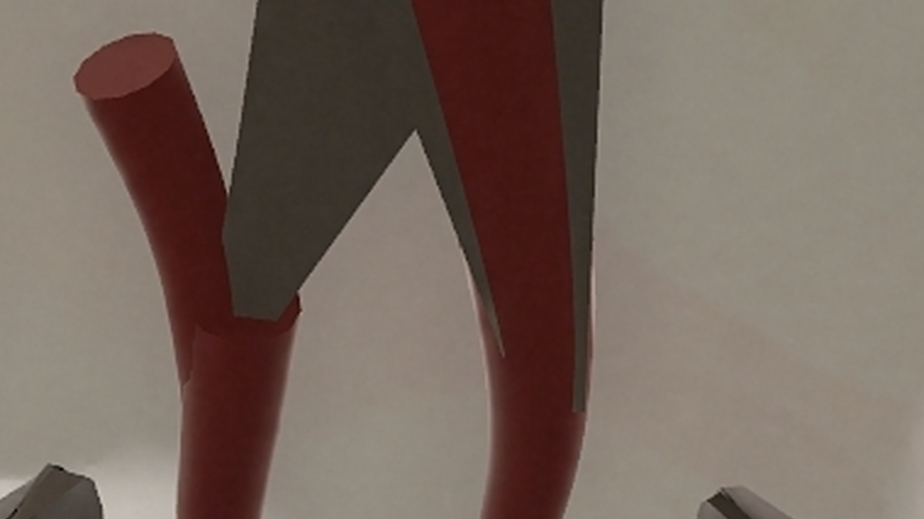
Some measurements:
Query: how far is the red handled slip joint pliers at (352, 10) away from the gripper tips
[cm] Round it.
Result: Approximately 6 cm.
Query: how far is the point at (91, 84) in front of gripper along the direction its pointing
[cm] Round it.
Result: Approximately 1 cm.
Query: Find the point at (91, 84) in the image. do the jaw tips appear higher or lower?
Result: Lower.
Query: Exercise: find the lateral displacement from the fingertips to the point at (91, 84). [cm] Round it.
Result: Left: 3 cm.
